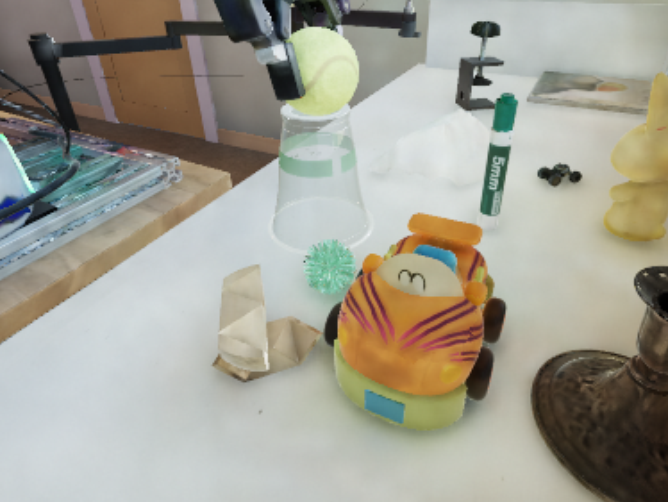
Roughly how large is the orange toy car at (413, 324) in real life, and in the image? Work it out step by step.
Real span ≈ 12.7 cm
Edges: (391, 423), (439, 216)
Span in the image = √((439 − 391)² + (423 − 216)²) = 212 px
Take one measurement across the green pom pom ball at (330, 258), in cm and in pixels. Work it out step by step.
Real span ≈ 3.8 cm
Edges: (330, 239), (330, 294)
Span in the image = 294 − 239 = 55 px
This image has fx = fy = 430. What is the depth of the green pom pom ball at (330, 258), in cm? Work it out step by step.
Depth = focal length × real span ÷ span in the image = 430 × 3.8 ÷ 55 = 29.7 cm
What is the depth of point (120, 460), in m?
0.215
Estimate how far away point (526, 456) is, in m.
0.214
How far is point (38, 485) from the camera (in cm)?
20.5
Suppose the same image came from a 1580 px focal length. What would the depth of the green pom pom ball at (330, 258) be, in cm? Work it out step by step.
Depth = focal length × real span ÷ span in the image = 1580 × 3.8 ÷ 55 = 109.2 cm
